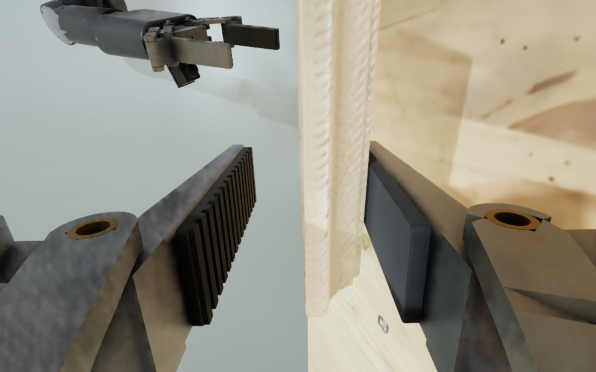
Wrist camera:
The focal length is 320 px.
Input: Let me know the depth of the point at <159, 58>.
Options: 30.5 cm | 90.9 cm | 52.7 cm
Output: 30.5 cm
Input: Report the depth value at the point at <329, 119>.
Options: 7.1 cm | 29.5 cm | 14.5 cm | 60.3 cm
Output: 7.1 cm
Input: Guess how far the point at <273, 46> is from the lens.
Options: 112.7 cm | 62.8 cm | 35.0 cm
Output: 35.0 cm
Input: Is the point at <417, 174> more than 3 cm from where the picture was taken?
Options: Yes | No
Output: Yes
